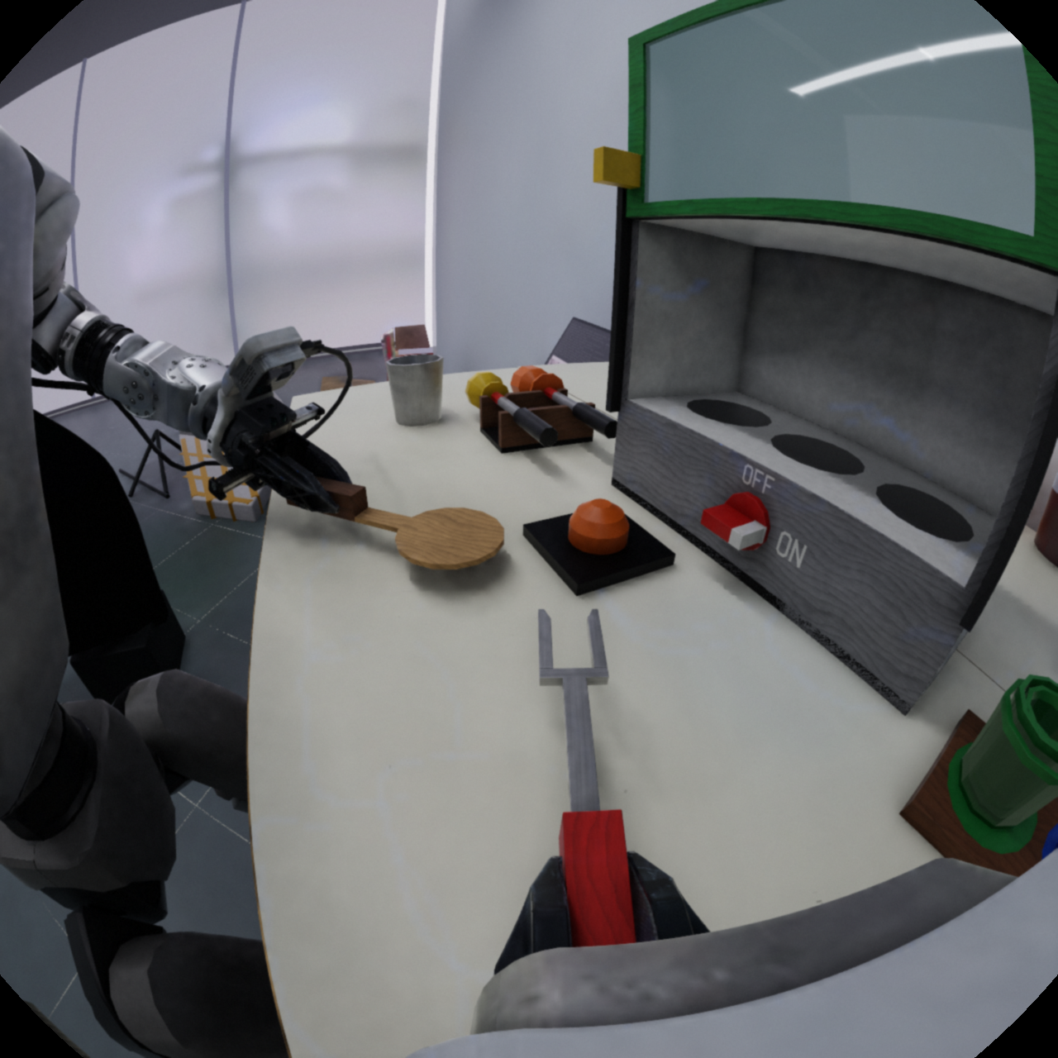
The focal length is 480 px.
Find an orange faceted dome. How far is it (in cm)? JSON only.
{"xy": [602, 531], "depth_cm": 29.5}
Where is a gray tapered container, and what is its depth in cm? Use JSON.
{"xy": [425, 379], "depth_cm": 51.6}
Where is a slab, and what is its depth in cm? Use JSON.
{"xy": [642, 558], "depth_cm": 29.9}
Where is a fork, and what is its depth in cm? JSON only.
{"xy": [588, 846], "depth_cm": 10.2}
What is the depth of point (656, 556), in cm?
30.1
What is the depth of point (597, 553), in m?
0.30
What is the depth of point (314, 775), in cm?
17.0
